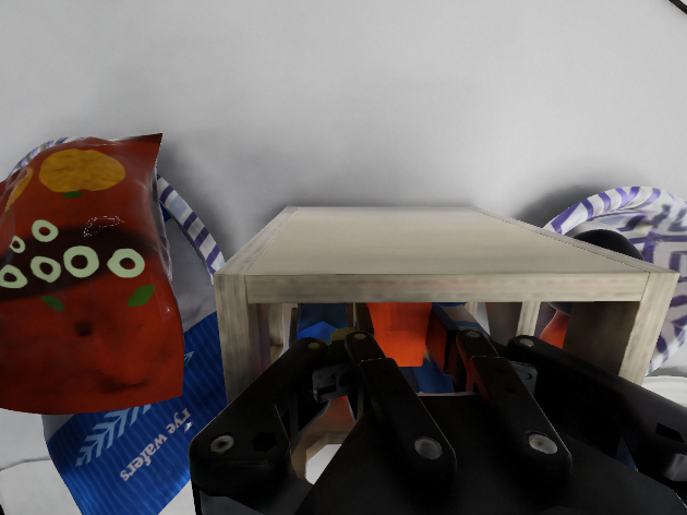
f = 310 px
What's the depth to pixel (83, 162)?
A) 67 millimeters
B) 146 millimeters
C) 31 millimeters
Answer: B)
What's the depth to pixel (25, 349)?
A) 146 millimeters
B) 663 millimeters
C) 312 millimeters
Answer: A)
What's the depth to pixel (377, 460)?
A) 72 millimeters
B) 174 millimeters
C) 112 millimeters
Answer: A)
